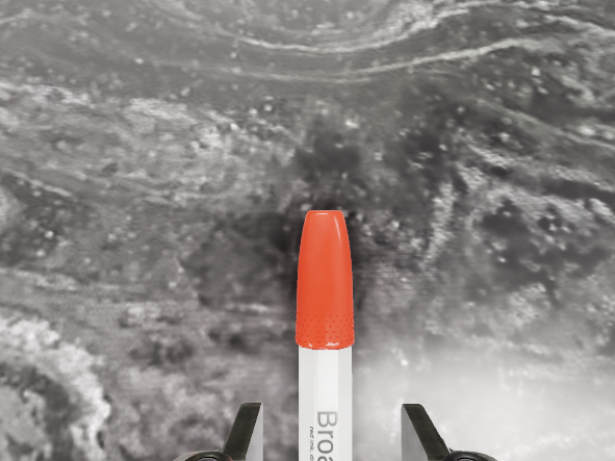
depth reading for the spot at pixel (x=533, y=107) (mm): 182
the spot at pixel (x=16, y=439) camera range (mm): 187
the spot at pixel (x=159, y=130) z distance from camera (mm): 185
